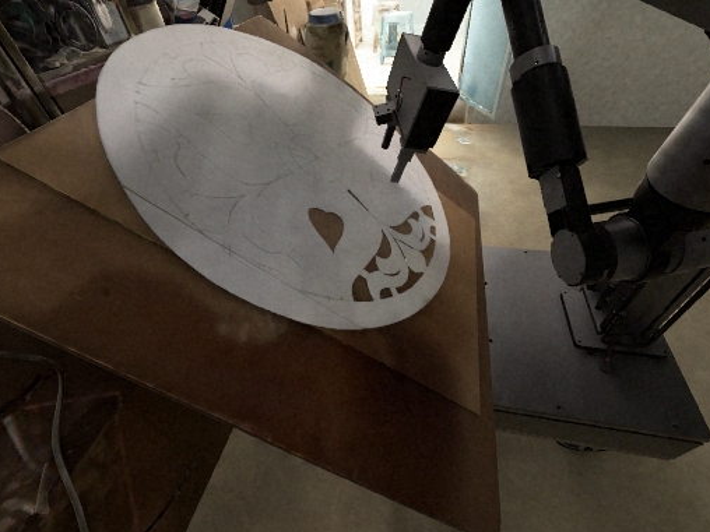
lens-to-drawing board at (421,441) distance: 16.9 inches
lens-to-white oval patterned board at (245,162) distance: 19.4 inches
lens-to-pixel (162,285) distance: 13.7 inches
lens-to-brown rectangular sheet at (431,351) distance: 20.3 inches
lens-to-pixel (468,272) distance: 27.1 inches
